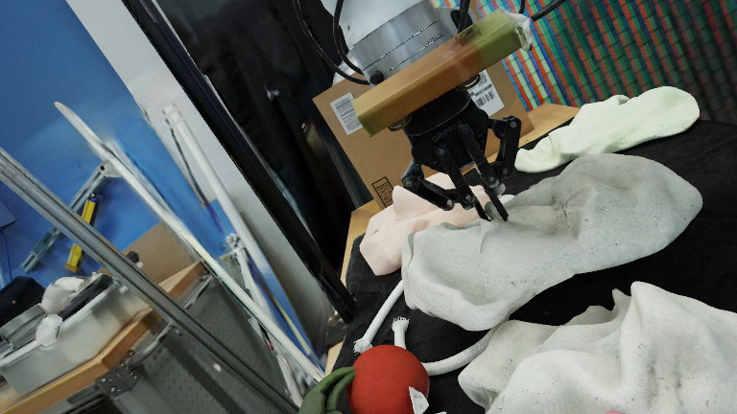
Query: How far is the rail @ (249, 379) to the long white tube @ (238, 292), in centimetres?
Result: Approx. 29.9 cm.
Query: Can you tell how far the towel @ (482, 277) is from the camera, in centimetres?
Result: Approx. 43.4 cm.
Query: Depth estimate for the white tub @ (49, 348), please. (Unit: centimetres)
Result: Approx. 100.0 cm.
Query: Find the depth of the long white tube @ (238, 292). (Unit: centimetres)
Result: Approx. 139.6 cm.
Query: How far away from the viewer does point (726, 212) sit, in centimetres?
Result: Approx. 43.0 cm.
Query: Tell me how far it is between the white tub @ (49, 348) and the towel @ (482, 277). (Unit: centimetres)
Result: Approx. 103.1 cm.
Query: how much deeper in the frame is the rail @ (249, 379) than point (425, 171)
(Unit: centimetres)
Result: Approx. 18.7 cm.
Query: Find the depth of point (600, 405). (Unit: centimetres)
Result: Approx. 25.9 cm.
